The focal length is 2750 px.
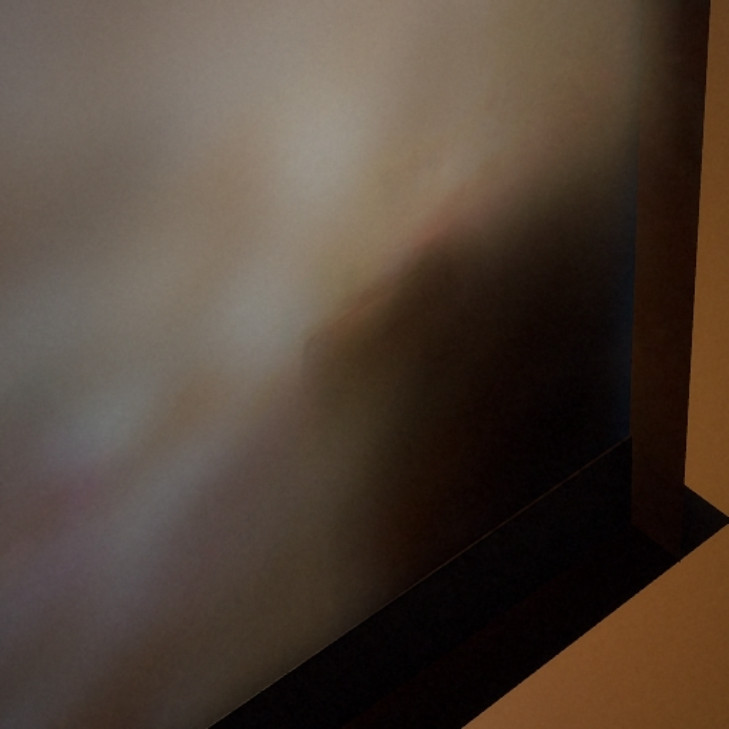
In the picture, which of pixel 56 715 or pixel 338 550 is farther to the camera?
pixel 338 550

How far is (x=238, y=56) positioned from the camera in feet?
9.183

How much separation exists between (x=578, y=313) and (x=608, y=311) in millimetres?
62

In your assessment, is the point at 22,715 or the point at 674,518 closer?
the point at 22,715

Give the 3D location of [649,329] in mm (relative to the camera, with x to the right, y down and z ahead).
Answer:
(371, -45, 3580)

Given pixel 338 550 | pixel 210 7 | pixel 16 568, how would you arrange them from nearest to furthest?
1. pixel 210 7
2. pixel 16 568
3. pixel 338 550

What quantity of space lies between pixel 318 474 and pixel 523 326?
335 mm

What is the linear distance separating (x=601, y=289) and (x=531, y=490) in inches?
12.45

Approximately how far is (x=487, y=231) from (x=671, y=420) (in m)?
0.523

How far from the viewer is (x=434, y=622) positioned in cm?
367.1

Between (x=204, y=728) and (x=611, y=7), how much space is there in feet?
3.370

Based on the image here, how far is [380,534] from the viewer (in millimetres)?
3473

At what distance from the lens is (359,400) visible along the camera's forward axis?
3279 mm

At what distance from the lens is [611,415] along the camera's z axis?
145.54 inches

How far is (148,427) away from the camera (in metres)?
3.034

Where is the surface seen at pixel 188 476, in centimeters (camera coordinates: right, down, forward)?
(-20.0, 12.7, 313.2)

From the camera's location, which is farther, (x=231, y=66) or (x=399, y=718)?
(x=399, y=718)

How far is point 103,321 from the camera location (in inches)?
113.50

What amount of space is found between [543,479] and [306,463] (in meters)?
0.498

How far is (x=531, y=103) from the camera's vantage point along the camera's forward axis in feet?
10.449

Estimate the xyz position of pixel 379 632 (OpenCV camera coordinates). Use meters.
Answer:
(0.020, 0.350, 3.593)

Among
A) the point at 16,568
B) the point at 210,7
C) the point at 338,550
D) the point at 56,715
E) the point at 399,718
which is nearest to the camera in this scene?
the point at 210,7

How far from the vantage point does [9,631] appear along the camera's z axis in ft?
10.057
